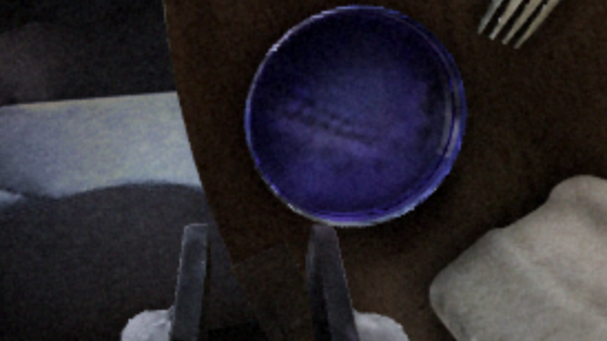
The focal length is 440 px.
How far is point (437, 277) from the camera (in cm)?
20.6
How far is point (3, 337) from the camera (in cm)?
106.9
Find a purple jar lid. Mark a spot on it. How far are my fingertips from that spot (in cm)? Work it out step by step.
Where the fingertips would meet: pixel (259, 244), depth ≈ 13.5 cm
Purple jar lid: pixel (324, 136), depth ≈ 19.9 cm
Forward = object depth - fingertip depth = 19.9 - 13.5 = 6.4 cm
Right of the fingertips ≈ 3.2 cm
Down from the fingertips ≈ -3.6 cm
Distance = √(forward² + right² + down²) = √(6.4² + 3.2² + (-3.6)²) = 8.0 cm
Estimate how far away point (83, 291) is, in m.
1.011
